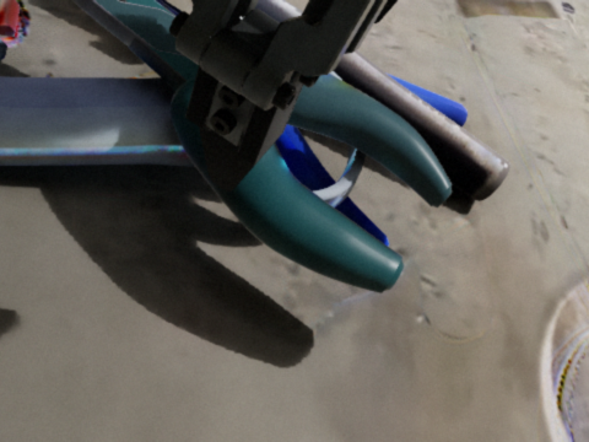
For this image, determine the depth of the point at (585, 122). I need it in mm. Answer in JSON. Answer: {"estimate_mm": 411}
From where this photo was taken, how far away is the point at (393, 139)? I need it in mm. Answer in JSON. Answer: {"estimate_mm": 305}
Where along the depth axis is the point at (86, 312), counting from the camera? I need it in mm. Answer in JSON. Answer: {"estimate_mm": 273}
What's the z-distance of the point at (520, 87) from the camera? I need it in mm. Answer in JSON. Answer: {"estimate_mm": 410}
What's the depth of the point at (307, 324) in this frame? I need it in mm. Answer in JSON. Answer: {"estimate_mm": 297}
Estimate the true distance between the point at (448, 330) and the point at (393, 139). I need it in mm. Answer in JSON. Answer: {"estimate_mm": 66}
